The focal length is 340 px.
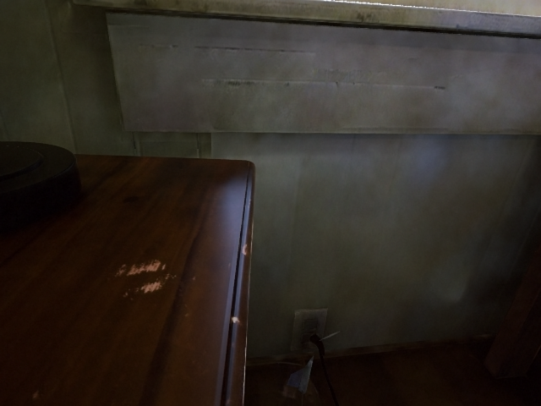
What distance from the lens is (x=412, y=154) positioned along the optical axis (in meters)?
0.57

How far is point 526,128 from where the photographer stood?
1.885 ft

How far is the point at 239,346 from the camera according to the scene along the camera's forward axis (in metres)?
0.16

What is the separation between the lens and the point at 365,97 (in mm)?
505

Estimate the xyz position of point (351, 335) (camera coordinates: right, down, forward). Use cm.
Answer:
(17.9, 29.3, 75.0)

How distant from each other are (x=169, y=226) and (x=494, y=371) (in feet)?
2.67

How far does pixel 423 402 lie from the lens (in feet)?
2.21

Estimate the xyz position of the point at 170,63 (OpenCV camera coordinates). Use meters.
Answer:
(-0.131, -0.183, 0.442)

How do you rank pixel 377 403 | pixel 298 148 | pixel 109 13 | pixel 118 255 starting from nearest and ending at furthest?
pixel 118 255
pixel 109 13
pixel 298 148
pixel 377 403

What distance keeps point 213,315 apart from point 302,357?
642 mm

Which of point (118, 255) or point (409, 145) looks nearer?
point (118, 255)

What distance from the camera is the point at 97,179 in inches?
12.85

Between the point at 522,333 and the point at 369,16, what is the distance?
26.27 inches

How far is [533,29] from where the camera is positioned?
47.1 centimetres

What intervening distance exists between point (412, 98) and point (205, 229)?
416mm

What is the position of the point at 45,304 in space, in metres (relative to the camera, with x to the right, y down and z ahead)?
(-0.117, 0.053, 0.175)

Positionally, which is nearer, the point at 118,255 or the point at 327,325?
the point at 118,255

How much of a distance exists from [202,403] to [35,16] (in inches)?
19.14

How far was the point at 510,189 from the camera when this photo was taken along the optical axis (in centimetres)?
64.1

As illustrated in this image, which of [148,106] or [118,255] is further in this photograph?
[148,106]

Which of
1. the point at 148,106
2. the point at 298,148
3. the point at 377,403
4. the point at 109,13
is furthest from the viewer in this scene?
the point at 377,403

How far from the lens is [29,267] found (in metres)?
0.20

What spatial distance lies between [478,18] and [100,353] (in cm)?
56.0
